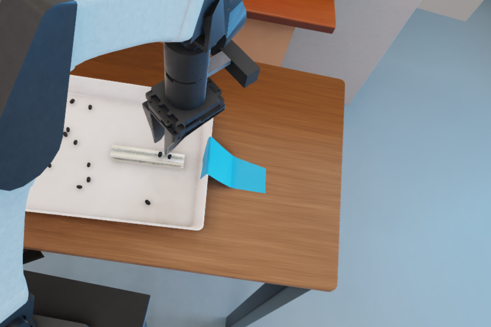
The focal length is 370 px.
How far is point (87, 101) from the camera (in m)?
0.673
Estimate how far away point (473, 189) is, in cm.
166.1
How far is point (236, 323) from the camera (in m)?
1.094
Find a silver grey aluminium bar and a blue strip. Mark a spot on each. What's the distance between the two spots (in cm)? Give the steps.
Silver grey aluminium bar: pixel (136, 157), depth ≈ 62.0 cm
Blue strip: pixel (213, 155), depth ≈ 63.5 cm
Offset in the image plane ≈ 12.8 cm
Depth offset = 63.5 - 62.0 = 1.5 cm
Straight-line distance = √(offset in the image plane² + depth offset²) = √(12.8² + 1.5²) = 12.9 cm
